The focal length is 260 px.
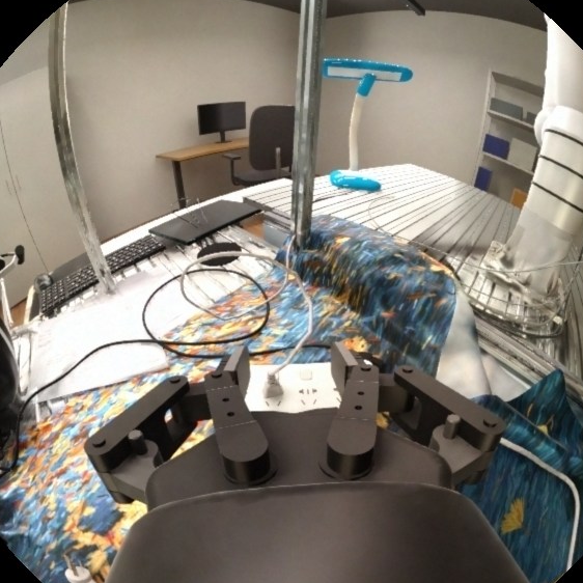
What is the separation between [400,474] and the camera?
0.162 ft

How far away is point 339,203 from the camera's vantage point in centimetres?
66.9

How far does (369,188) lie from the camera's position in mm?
765

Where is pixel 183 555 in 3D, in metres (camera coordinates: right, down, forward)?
(-0.012, 0.027, 0.016)

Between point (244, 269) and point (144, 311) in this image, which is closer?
point (144, 311)

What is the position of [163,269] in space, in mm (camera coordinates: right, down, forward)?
(-294, -53, 552)

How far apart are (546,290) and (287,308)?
1.756 feet

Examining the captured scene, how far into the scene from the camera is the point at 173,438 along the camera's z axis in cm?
8.9

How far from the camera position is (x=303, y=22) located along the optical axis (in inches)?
10.20

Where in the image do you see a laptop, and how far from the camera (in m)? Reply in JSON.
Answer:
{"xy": [177, 228], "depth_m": 0.684}

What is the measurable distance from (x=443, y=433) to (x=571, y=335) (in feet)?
1.79

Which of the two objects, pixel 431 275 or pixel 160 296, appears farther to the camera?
pixel 160 296

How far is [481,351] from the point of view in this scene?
12.93 inches

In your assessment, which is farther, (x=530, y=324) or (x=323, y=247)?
(x=323, y=247)

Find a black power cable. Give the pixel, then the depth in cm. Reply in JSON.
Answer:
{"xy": [31, 396], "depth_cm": 24.5}

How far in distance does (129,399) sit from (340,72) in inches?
35.98

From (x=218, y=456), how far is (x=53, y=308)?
0.66 m

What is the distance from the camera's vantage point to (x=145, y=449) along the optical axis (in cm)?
6.5

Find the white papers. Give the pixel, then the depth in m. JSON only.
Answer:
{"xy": [53, 357], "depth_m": 0.334}

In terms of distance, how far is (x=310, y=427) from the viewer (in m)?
0.07

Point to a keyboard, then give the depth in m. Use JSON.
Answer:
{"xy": [85, 276], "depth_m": 0.525}
